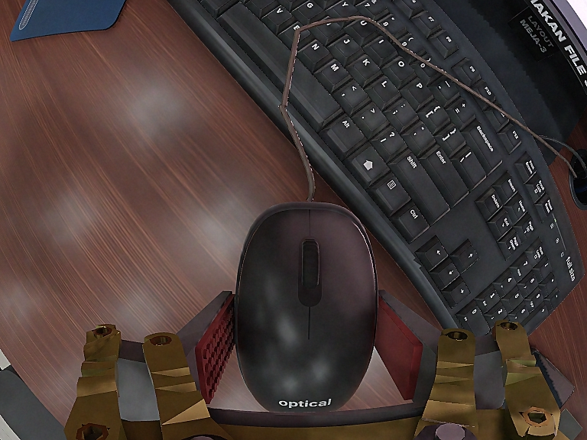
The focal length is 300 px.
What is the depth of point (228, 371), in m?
0.21
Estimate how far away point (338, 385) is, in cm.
10.4
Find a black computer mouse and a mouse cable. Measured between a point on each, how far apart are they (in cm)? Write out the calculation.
Black computer mouse: pixel (331, 266), depth: about 10.7 cm
Mouse cable: pixel (302, 152), depth: about 12.2 cm
Gap across the image: about 4.7 cm
Depth gap = 12.2 - 10.7 = 1.5 cm
Straight-line distance = sqrt(gap across the image^2 + depth gap^2) = sqrt(4.7^2 + 1.5^2) = 4.9 cm
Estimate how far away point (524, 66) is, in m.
0.18
